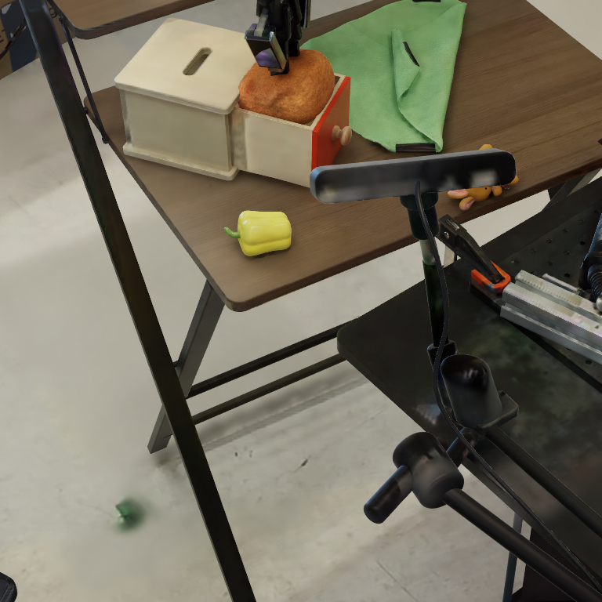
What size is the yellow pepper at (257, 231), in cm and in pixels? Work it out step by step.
Real span ~ 6.8 cm
Opposite edges: (231, 237), (290, 224)
Span in pixels = sqrt((290 - 231)**2 + (237 - 224)**2) = 60 px
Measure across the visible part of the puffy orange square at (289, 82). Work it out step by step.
Real span ~ 10.3 cm
Opposite edges: (247, 71), (332, 93)
Span in pixels = sqrt((332 - 247)**2 + (93 - 71)**2) = 88 px
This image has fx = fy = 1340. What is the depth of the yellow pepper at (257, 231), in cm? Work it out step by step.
Depth = focal length * real span / span in pixels = 1340 * 6.8 / 60 = 151.9 cm
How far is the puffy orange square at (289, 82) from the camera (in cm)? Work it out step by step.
Depth = focal length * real span / span in pixels = 1340 * 10.3 / 88 = 156.8 cm
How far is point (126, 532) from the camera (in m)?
2.125
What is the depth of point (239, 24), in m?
3.140
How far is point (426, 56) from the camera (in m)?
1.778
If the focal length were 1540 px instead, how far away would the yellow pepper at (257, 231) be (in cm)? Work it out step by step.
Depth = focal length * real span / span in pixels = 1540 * 6.8 / 60 = 174.5 cm
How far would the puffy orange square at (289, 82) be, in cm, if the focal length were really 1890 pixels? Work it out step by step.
Depth = focal length * real span / span in pixels = 1890 * 10.3 / 88 = 221.2 cm
